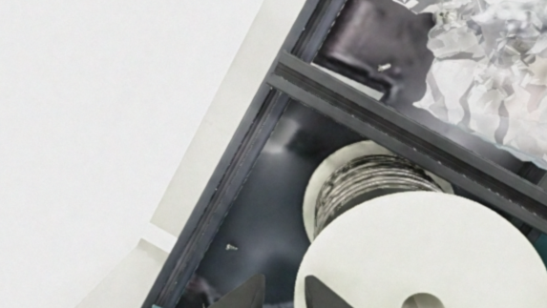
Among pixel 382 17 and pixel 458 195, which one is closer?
pixel 382 17

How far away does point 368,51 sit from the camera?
0.19m

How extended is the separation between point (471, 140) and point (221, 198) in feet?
0.54

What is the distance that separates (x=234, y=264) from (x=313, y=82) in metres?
0.15

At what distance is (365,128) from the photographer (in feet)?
0.54

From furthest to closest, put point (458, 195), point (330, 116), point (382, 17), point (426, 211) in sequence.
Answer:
point (458, 195), point (382, 17), point (330, 116), point (426, 211)

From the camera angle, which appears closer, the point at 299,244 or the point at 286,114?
the point at 286,114

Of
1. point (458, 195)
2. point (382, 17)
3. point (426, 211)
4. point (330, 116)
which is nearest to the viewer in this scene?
point (426, 211)

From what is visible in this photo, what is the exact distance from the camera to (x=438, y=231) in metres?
0.13

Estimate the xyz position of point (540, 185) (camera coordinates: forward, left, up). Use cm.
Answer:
(18.1, -15.6, -1.8)

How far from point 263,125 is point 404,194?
0.09 m

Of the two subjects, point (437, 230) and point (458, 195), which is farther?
point (458, 195)

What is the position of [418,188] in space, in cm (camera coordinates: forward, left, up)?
(16.2, -7.4, -1.6)

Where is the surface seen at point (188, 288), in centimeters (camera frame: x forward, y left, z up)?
(25.5, 6.0, -9.5)

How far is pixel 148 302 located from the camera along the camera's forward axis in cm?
23.7

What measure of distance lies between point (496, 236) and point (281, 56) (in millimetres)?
121

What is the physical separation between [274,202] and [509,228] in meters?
0.14

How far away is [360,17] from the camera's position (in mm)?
186

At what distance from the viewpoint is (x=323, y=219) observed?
173mm

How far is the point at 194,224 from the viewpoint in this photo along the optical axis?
216mm

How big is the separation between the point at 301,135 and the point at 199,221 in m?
0.09

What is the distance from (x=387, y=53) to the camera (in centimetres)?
19.0

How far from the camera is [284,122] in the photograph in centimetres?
21.1
